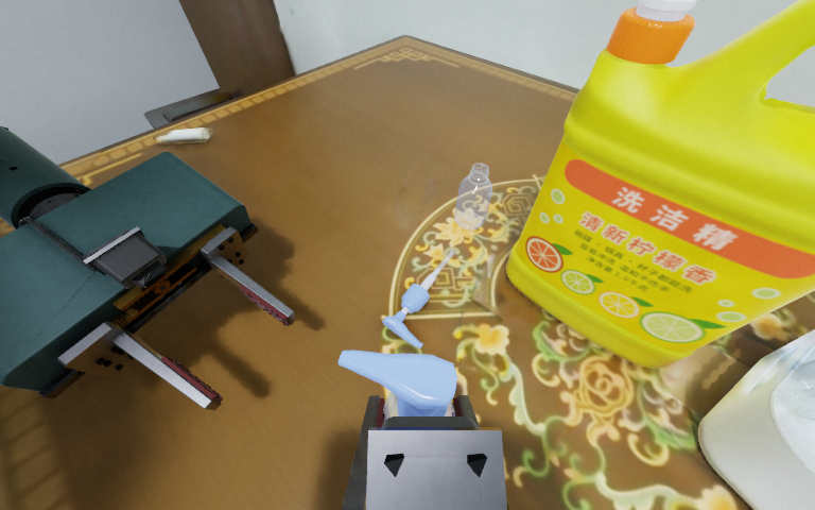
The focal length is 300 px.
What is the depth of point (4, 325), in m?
0.157
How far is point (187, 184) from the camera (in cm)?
22.1
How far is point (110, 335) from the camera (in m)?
0.171
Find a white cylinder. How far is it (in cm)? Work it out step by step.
Pixel: (188, 135)
Edge pixels: (154, 136), (208, 133)
Apparent size = √((208 - 154)² + (136 - 133)²) = 54 px
Real size ≈ 7.7 cm
Depth = focal length × real size / apparent size = 300 × 7.7 / 54 = 42.8 cm
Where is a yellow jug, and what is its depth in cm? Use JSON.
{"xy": [646, 199], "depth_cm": 16.3}
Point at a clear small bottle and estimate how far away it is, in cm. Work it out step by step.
Pixel: (472, 219)
Edge pixels: (466, 229), (482, 162)
Apparent size = √((482 - 466)² + (229 - 162)²) = 69 px
Real size ≈ 7.3 cm
Depth = focal length × real size / apparent size = 300 × 7.3 / 69 = 31.7 cm
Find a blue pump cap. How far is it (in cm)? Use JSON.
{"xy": [413, 374], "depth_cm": 9.7}
